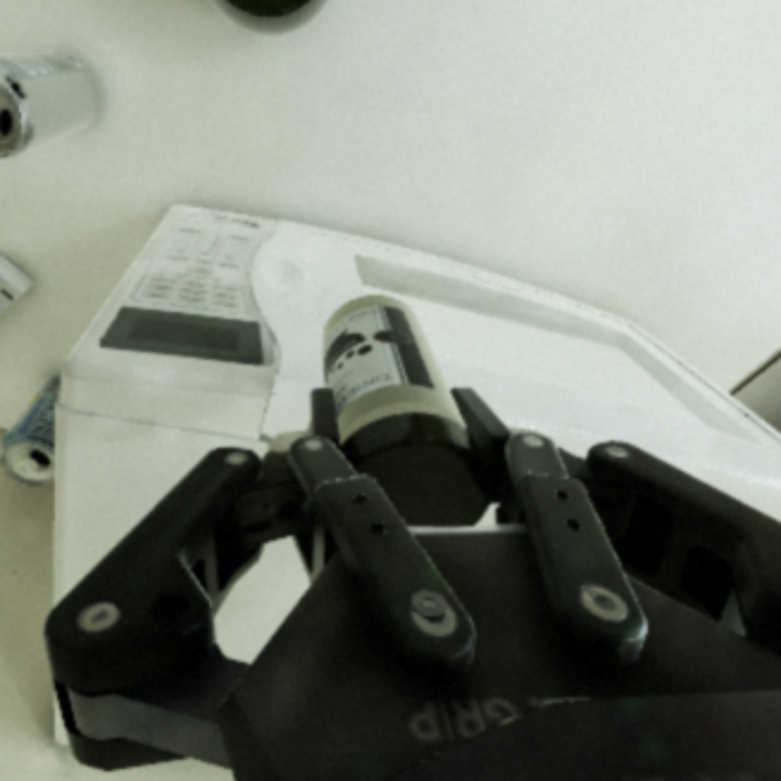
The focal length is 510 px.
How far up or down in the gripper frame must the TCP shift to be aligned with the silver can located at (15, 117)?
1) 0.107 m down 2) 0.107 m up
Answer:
2
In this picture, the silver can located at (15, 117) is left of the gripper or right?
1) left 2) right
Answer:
1
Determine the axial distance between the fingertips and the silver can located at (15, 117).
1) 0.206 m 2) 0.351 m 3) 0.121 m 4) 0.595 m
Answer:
1
